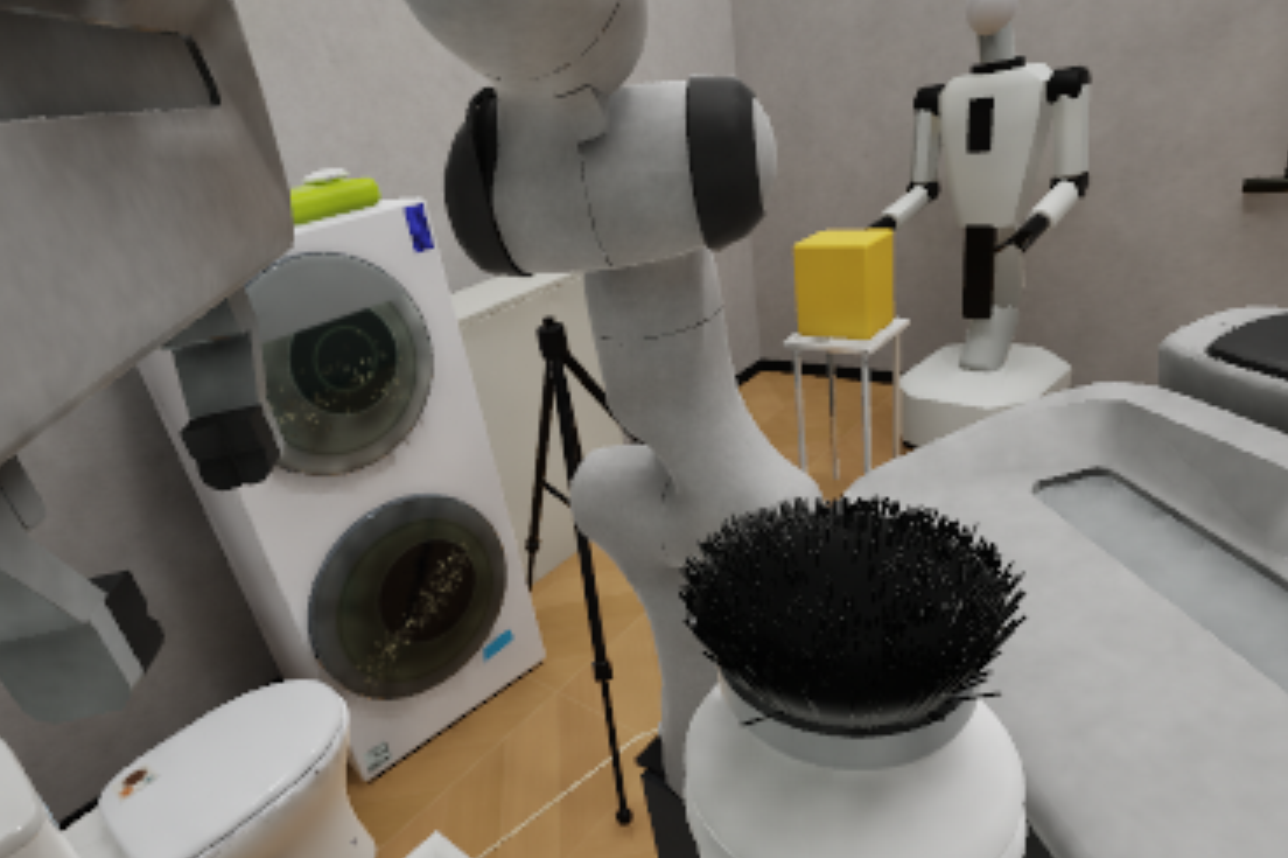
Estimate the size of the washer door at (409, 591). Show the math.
Real size ≈ 53.6 cm
Edge pixels: (357, 696), (456, 497)
Apparent size = √((456 − 357)² + (696 − 497)²) = 222 px
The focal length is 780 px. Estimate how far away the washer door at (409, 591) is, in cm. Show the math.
Depth = focal length × real size ÷ apparent size = 780 × 53.6 ÷ 222 = 188.3 cm
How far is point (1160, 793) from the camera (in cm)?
10.6
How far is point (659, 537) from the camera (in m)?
0.70
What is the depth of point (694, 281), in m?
0.59
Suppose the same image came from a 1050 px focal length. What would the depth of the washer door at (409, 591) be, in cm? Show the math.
Depth = focal length × real size ÷ apparent size = 1050 × 53.6 ÷ 222 = 253.5 cm
